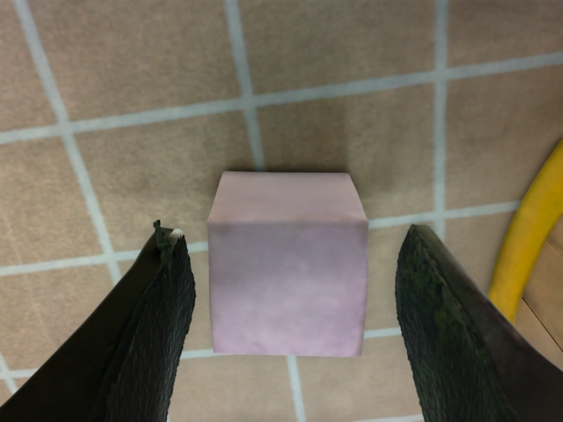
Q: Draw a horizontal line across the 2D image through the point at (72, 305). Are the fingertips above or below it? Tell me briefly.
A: The fingertips appear above the point at (72, 305) in the 2D image.
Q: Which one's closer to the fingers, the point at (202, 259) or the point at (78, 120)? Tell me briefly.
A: The nearer one: the point at (202, 259).
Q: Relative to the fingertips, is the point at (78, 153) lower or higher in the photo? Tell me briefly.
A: In the photo, the point at (78, 153) appears higher than the fingertips.
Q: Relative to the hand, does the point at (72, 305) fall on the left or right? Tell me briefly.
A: From what I can see, left.
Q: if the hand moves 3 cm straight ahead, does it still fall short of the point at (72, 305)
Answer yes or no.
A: No.
